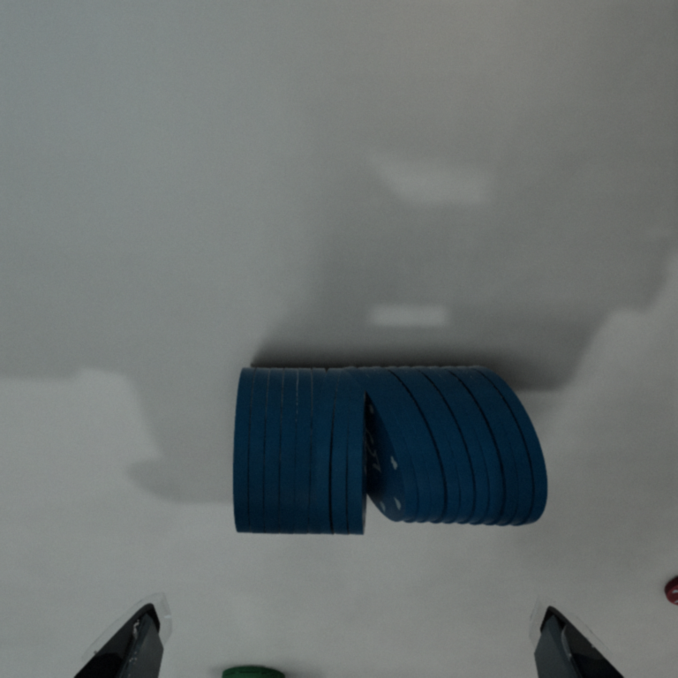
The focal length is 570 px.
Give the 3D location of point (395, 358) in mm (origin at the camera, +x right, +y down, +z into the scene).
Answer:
(14, 5, 143)

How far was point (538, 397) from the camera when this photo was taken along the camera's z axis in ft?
0.50

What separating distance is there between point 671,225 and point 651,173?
1.4cm

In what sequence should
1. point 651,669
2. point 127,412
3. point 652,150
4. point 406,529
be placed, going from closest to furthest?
point 652,150 → point 127,412 → point 406,529 → point 651,669

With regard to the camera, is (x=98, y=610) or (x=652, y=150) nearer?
(x=652, y=150)

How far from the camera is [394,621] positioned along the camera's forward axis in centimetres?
28.0

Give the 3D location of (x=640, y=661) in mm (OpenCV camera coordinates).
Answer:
(169, 180, 319)

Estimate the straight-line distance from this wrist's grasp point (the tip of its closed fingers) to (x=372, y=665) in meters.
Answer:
0.26

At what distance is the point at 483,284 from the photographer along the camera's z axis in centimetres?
12.5

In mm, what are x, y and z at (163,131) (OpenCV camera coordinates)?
(-31, -37, 101)

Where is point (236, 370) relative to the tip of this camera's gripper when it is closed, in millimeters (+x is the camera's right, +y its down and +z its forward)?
(-28, -47, 34)

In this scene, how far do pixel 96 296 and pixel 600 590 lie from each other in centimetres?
23.7

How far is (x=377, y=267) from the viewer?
0.12 m

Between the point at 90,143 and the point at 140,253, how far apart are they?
25 mm

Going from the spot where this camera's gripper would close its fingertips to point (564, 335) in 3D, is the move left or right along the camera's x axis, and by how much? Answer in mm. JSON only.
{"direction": "right", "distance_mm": 52}

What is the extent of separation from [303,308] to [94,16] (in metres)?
0.07

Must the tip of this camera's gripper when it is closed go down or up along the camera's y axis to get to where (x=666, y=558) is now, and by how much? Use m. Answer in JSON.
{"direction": "down", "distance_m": 0.030}

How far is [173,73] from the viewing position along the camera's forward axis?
0.09 m

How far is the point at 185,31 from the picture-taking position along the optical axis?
89 millimetres

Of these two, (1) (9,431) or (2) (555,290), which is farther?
(1) (9,431)

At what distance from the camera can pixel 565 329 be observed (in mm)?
134

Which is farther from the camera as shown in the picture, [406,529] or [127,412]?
[406,529]

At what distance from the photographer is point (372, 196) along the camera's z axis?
11.0cm

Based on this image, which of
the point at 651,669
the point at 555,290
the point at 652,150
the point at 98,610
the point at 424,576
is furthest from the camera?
the point at 651,669

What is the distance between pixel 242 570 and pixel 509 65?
0.706 ft

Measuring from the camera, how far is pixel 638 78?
0.305 feet

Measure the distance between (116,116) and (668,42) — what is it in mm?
91
